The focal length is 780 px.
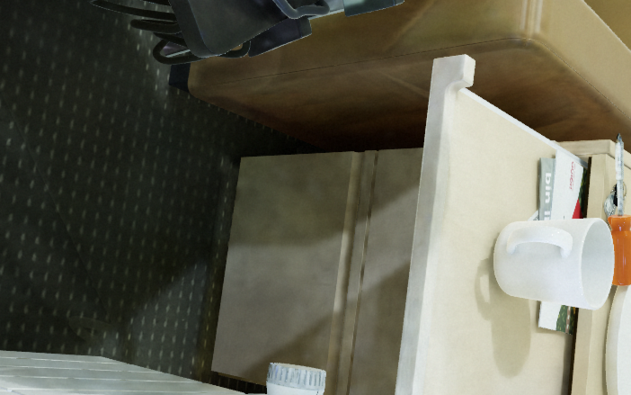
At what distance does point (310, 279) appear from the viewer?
48.85 inches

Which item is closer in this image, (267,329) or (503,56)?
(503,56)

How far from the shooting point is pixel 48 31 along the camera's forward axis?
1.189 meters

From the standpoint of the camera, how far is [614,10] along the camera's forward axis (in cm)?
141.3

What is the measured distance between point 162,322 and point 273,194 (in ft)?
0.989

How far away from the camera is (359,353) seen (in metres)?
1.152

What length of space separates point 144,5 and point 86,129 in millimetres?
249

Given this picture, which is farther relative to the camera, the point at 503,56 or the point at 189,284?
the point at 189,284

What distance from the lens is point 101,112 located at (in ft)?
4.141

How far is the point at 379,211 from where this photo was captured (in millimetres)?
1181

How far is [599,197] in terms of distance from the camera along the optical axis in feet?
3.262

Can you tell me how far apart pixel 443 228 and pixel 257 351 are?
1.988 ft

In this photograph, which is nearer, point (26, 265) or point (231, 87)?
point (26, 265)

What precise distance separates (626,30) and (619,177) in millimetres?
525

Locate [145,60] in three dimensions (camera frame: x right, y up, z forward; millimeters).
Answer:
(-294, 235, 1332)

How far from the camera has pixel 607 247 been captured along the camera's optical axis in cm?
83.4

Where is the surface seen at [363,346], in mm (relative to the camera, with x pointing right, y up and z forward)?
(71, -221, 1150)
